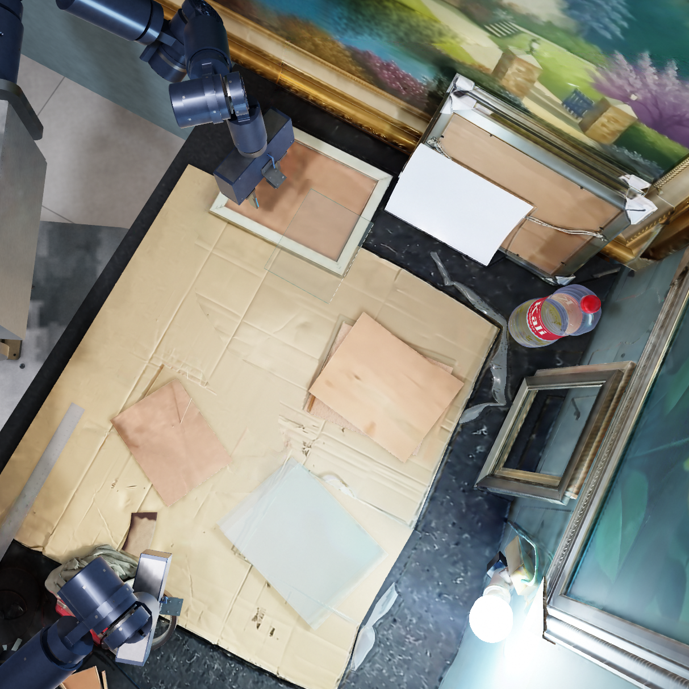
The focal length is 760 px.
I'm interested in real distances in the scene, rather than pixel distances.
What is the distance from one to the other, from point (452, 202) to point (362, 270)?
229 millimetres

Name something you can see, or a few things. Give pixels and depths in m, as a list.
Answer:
- large cardboard sheet (146, 328): 1.510 m
- glass pane (301, 570): 1.451 m
- white sheet (467, 229): 1.579 m
- small clear pane (320, 249): 1.568 m

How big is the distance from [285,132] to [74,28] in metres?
1.053

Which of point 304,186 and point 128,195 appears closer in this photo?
point 304,186

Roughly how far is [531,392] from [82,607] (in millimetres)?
959

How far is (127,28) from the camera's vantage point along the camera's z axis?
1.248 m

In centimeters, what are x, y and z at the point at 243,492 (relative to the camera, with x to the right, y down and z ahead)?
(-19.6, 28.7, 147.8)

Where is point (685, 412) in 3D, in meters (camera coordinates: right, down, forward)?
(0.485, 0.097, 1.083)

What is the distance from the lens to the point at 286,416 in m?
1.513

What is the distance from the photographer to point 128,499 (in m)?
1.449

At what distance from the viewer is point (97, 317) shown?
1501 mm

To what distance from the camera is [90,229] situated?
1905mm

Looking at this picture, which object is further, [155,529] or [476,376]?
[476,376]

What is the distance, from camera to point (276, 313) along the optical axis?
154.7 cm

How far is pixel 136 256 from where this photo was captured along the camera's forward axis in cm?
153.2

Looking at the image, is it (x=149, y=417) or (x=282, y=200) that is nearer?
(x=149, y=417)

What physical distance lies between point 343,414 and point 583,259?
57.5 centimetres

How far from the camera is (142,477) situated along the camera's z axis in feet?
4.788
